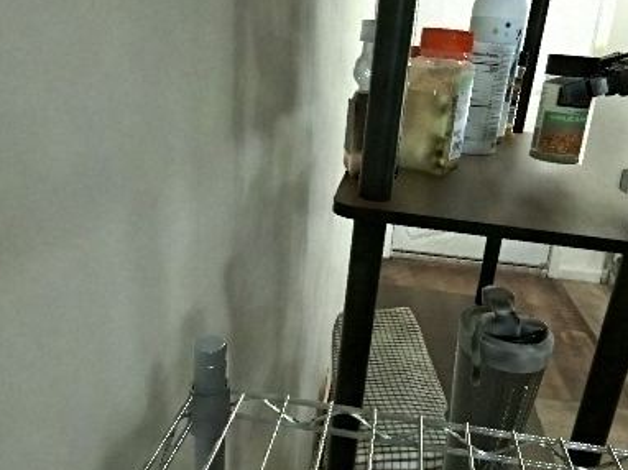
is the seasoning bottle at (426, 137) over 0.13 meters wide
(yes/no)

no

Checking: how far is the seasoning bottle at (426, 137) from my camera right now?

0.536 meters

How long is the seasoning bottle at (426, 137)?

0.126 meters

